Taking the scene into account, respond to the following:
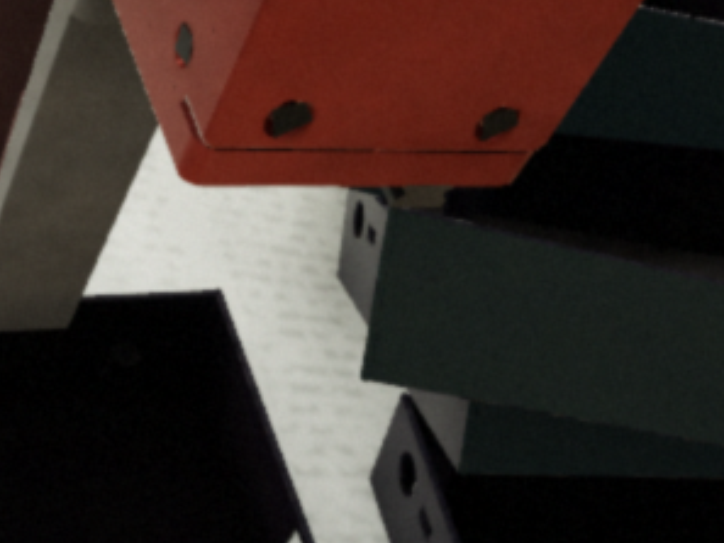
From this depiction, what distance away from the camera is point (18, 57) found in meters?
0.269

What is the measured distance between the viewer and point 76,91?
0.229m

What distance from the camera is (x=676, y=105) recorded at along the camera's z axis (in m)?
0.311

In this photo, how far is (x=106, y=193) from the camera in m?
0.252

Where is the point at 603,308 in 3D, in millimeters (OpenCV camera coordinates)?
(36, 6, 232)

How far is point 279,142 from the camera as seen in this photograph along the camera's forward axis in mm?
159

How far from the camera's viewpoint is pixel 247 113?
153mm

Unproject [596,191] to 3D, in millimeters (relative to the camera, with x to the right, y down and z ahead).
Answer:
(50, -17, 335)

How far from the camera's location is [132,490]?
305mm

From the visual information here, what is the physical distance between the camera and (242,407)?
1.012ft

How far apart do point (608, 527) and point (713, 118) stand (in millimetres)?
91

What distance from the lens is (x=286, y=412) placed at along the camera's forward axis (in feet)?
1.108

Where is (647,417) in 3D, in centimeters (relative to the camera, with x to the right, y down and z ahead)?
(4.4, 2.2, 23.7)
